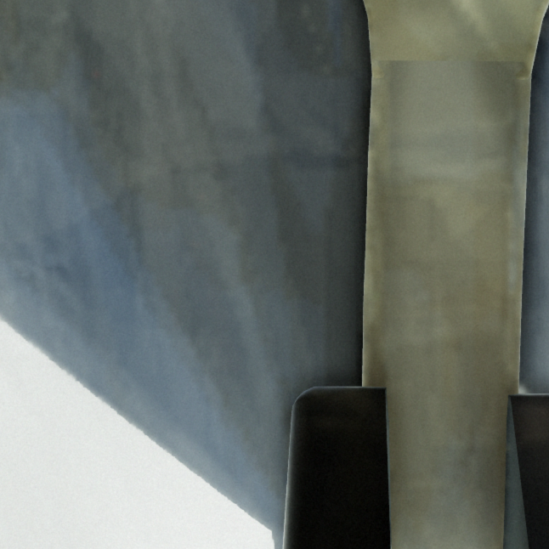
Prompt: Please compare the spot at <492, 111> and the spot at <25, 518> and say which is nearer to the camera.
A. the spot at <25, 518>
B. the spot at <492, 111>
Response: B

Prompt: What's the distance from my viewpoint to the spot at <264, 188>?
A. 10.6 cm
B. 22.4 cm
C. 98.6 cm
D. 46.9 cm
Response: A

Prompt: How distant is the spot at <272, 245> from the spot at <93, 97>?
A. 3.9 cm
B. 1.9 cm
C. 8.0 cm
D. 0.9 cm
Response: B

